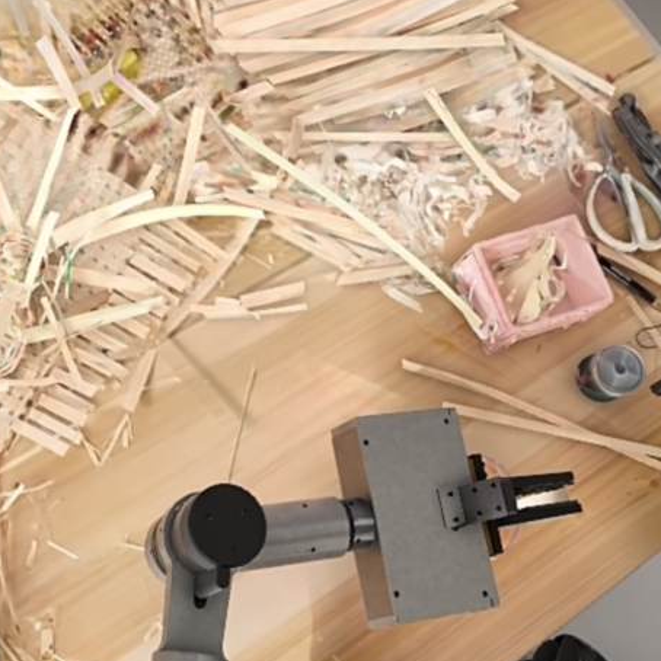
### Measure the thread spool at pixel (597, 383) to the unfinished woven basket at pixel (53, 240), straight line. In cm, please. Don't use digits.
fifty-one centimetres

### If you stretched a string from point (543, 275) straight to the pale bamboo strip at pixel (382, 235), how long would it be, in cm? Don't use digits.
fifteen centimetres

### From this vantage point, how far off is the pale bamboo strip at pixel (382, 235), in cm? Don't use digits.
one hundred eighteen centimetres

### depth of point (390, 293)
In cm, please. Don't use digits.
one hundred twenty centimetres

### Checking: how far is the thread spool at pixel (597, 383) from my camera right now, in cm? Don't use digits.
one hundred nineteen centimetres

### Judging from the image, how far is point (386, 577) from point (390, 293), in cm? Don't use digits.
thirty-seven centimetres

### Let me know the depth of the unfinished woven basket at pixel (53, 240). In cm, please. Don't use digits.
one hundred ten centimetres

